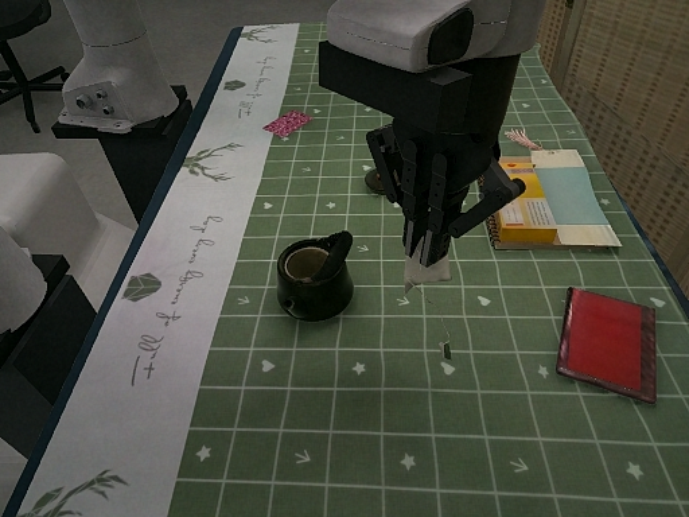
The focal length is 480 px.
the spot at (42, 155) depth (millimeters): 814
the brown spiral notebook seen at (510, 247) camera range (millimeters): 633
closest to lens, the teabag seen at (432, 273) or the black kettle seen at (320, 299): teabag
